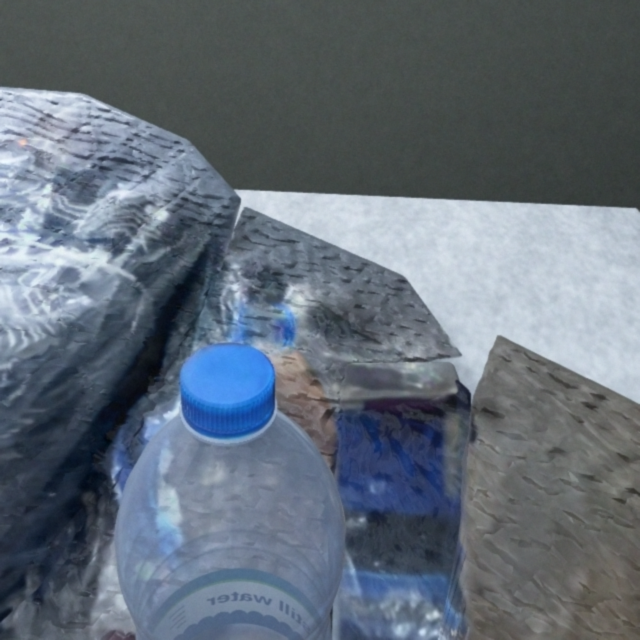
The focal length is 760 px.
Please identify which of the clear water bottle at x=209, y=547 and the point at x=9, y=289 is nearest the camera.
Comparing the clear water bottle at x=209, y=547 and the point at x=9, y=289, the smaller distance from the camera belongs to the clear water bottle at x=209, y=547.
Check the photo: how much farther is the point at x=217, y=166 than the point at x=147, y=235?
From the viewpoint, the point at x=217, y=166 is farther than the point at x=147, y=235 by approximately 755 mm.
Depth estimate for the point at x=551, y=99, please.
The distance between the camera and the point at x=551, y=99 comes out to 1352 mm.
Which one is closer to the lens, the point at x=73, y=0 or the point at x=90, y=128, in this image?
When the point at x=73, y=0 and the point at x=90, y=128 are compared by distance to the camera, the closer is the point at x=90, y=128.
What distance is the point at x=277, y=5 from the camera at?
Along the camera's viewing axis, the point at x=277, y=5 is 1252 mm out.
